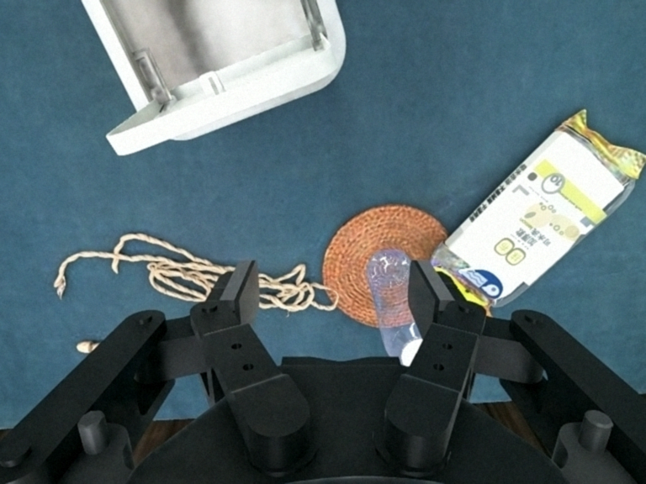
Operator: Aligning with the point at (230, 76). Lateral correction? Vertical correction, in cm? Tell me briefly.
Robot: 6.9 cm left and 8.6 cm up in the tool frame.
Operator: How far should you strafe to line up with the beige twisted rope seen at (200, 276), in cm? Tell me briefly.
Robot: My estimate is 15.1 cm left.
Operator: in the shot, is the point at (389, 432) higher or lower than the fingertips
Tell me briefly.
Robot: The point at (389, 432) is lower in the shot.
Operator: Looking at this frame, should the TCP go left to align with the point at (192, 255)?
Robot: Yes
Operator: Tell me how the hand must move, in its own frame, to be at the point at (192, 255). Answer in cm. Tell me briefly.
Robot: It's 15.8 cm left, 10.5 cm down and 27.7 cm forward.
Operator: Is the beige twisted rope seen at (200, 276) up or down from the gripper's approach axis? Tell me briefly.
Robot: Move the gripper down.
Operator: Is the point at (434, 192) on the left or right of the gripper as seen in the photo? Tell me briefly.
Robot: Looks like right.
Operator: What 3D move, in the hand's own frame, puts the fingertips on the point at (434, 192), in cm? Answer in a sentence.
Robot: Move the gripper 12.0 cm right, 3.0 cm down and 28.1 cm forward.
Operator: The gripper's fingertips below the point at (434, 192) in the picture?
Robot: Yes.
